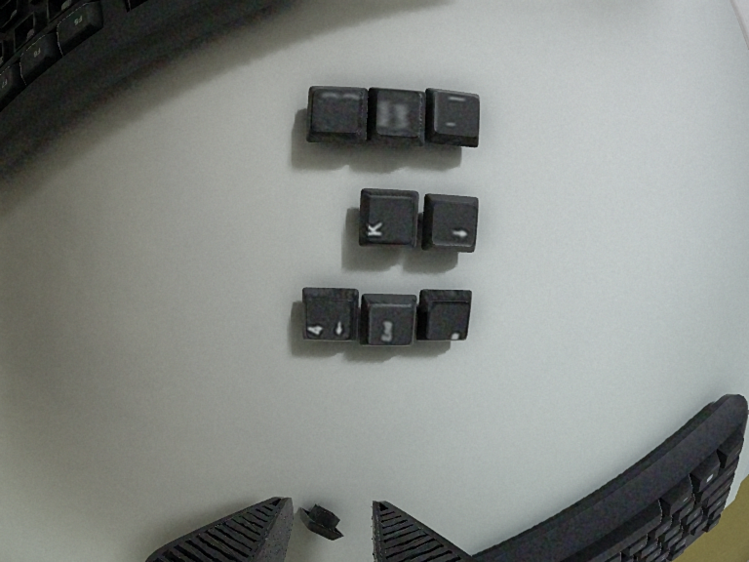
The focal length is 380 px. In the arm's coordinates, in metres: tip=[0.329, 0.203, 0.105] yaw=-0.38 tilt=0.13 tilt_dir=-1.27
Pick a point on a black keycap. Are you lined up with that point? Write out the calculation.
Black keycap: pixel (377, 327)
Going straight down, the gripper lands at: (332, 451)
Gap right in the picture ≈ 0.017 m
Gap up in the picture ≈ 0.057 m
Picture right, in the arm's axes = (cos(yaw), sin(yaw)) = (cos(-0.38), sin(-0.38)) = (0.929, -0.371)
Picture up, in the arm's axes = (-sin(yaw), cos(yaw)) = (0.371, 0.929)
Move = gap right * picture right + gap up * picture up = 0.017 * (0.929, -0.371) + 0.057 * (0.371, 0.929) = (0.037, 0.047) m
New position = tip + move = (0.329, 0.203) + (0.037, 0.047) = (0.366, 0.250) m
Length of the move = sqrt(0.037^2 + 0.047^2) = 0.060 m
Lined up (within 0.02 m)? 0.060 >= 0.02, so no
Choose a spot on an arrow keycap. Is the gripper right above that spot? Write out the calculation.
Arrow keycap: pixel (440, 225)
Going straight down, the gripper lands at: (332, 451)
Gap right in the picture ≈ 0.037 m
Gap up in the picture ≈ 0.089 m
Picture right, in the arm's axes = (cos(yaw), sin(yaw)) = (cos(-0.38), sin(-0.38)) = (0.929, -0.371)
Picture up, in the arm's axes = (-sin(yaw), cos(yaw)) = (0.371, 0.929)
Move = gap right * picture right + gap up * picture up = 0.037 * (0.929, -0.371) + 0.089 * (0.371, 0.929) = (0.067, 0.069) m
New position = tip + move = (0.329, 0.203) + (0.067, 0.069) = (0.396, 0.272) m
Length of the move = sqrt(0.067^2 + 0.069^2) = 0.096 m
Lined up (within 0.02 m)? 0.096 >= 0.02, so no
